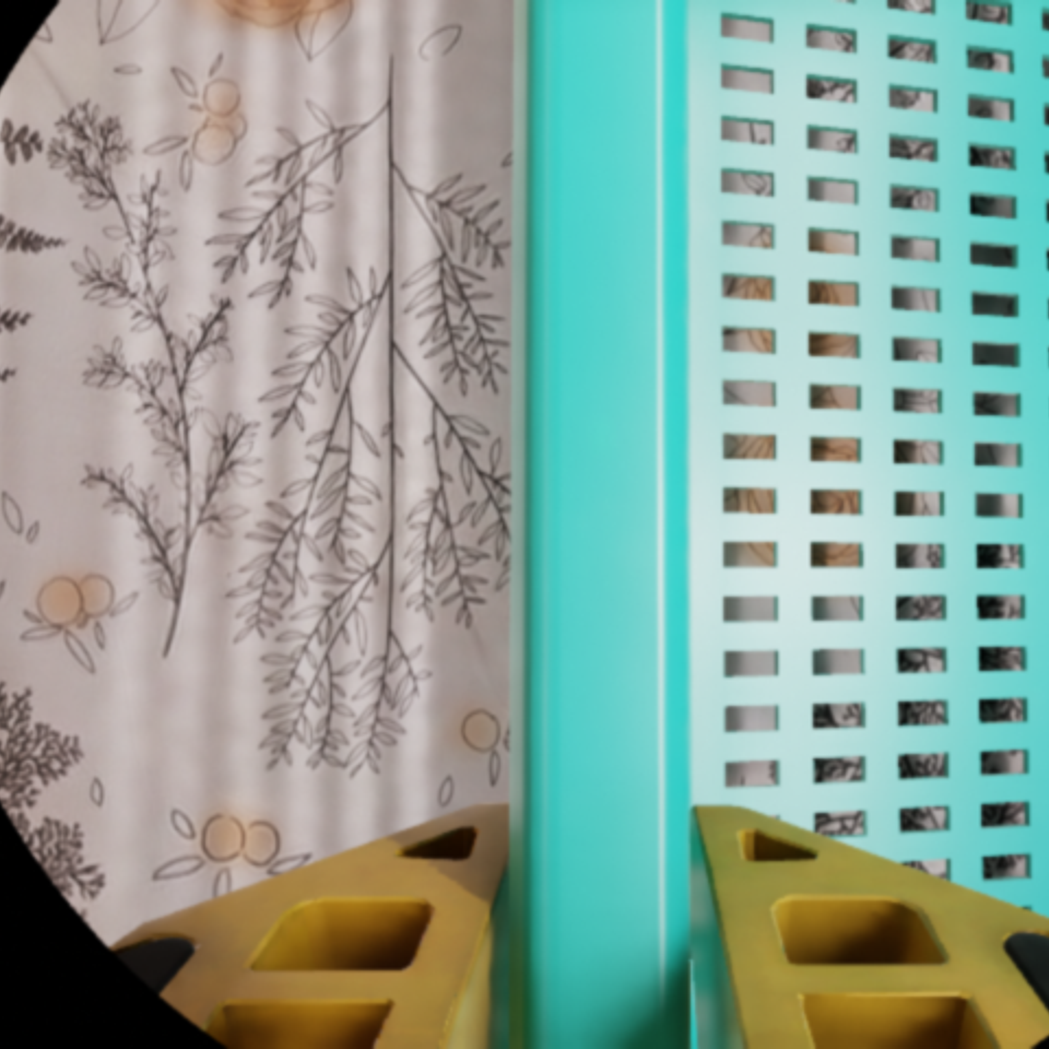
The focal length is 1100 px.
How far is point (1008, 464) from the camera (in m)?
0.24
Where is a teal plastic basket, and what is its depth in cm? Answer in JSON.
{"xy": [613, 706], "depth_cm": 7.8}
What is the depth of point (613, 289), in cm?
8.0
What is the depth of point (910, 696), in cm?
19.6
